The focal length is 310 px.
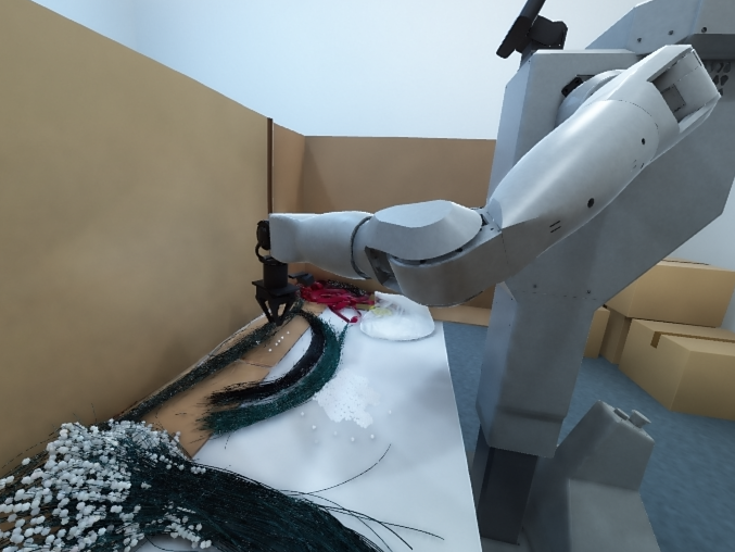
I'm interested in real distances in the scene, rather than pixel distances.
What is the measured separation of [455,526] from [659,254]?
2.085ft

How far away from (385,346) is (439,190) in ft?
2.011

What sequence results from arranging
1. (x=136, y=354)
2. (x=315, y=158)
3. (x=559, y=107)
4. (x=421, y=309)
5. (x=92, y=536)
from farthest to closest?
(x=315, y=158) > (x=421, y=309) > (x=559, y=107) > (x=136, y=354) > (x=92, y=536)

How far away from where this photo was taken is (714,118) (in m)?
0.587

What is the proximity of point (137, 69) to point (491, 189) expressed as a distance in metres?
0.768

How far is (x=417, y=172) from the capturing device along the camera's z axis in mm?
1146

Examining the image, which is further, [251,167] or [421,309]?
[421,309]

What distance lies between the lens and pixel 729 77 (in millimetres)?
569

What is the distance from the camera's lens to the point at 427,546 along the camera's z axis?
394mm

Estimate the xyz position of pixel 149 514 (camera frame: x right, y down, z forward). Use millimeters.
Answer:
(-257, 278, 362)

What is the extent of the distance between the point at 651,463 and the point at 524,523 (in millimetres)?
1110

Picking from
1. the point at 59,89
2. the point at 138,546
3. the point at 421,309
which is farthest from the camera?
the point at 421,309

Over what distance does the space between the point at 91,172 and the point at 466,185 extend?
3.429 ft

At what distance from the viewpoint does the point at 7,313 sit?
0.369 meters

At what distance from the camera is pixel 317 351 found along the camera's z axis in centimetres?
79.1

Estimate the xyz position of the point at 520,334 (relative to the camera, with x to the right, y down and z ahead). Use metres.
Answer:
(0.341, 0.127, 0.729)

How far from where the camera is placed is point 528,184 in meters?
0.343

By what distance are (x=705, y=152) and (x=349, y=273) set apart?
69.5 centimetres

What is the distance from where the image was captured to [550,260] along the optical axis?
68.1 cm

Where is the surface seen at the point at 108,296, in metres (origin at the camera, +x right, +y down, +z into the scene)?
(-0.429, 0.031, 0.492)

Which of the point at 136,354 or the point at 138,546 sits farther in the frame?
the point at 136,354

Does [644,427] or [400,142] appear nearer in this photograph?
[400,142]

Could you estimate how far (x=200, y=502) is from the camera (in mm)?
381
